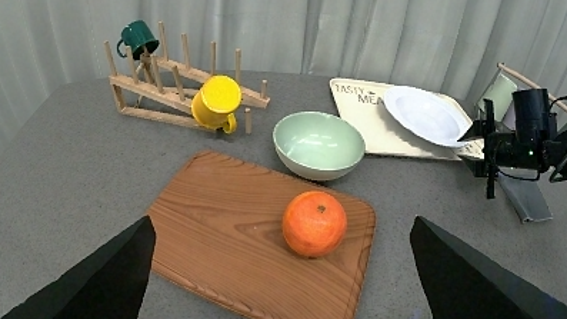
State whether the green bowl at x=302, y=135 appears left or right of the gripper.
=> Right.
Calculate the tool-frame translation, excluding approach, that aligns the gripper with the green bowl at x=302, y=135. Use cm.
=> 4.3 centimetres right, then 11.2 centimetres down.
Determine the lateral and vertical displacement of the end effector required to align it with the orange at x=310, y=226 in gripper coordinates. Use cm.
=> 3.3 centimetres right, then 12.2 centimetres down.
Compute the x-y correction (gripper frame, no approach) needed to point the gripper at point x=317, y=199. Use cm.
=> 4.2 centimetres right, then 10.6 centimetres down.
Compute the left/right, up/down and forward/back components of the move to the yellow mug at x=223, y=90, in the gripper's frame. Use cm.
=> 8.5 centimetres left, then 2.7 centimetres down, then 35.8 centimetres forward.
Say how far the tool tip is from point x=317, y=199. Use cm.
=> 20.9 centimetres.
